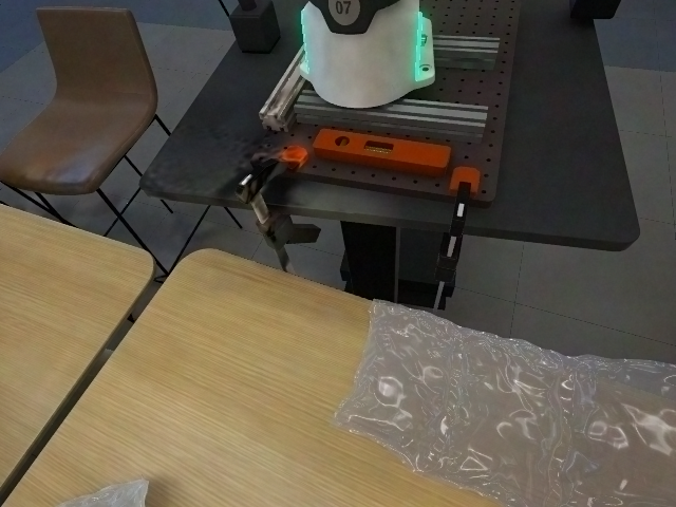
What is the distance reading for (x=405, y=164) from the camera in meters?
0.428

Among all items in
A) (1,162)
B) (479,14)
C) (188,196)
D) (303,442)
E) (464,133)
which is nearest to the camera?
(303,442)

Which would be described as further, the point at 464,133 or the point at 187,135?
the point at 187,135

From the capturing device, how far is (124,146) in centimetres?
116.0

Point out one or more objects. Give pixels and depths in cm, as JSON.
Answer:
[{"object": "spirit level", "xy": [336, 139], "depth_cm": 46.1}, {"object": "chair", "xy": [104, 96], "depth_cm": 131.0}]

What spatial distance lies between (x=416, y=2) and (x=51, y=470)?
69.0cm

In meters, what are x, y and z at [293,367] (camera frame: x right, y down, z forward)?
(-0.057, 0.145, 0.469)

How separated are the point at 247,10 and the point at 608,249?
0.626 meters

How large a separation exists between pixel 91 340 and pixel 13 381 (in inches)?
4.26

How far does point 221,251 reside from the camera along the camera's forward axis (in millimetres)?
580

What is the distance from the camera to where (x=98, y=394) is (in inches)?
18.87

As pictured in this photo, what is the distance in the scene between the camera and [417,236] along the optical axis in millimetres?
1492

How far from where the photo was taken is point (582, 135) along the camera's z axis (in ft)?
1.496

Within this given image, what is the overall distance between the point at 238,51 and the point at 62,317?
0.527 meters

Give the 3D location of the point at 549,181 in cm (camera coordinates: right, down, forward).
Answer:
(24.4, -8.3, 42.4)

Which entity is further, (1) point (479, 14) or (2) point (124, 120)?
(2) point (124, 120)

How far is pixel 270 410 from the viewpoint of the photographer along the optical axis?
444 mm

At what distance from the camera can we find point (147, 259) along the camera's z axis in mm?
592
